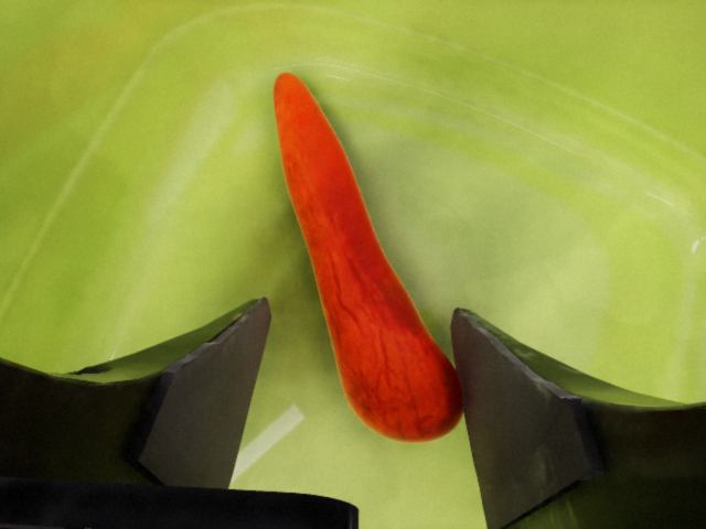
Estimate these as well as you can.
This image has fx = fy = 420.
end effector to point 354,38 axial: 8.5 cm
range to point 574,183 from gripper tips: 11.0 cm
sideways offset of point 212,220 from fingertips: Left 5.9 cm
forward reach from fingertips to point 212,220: 3.2 cm
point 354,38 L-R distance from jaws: Left 0.6 cm
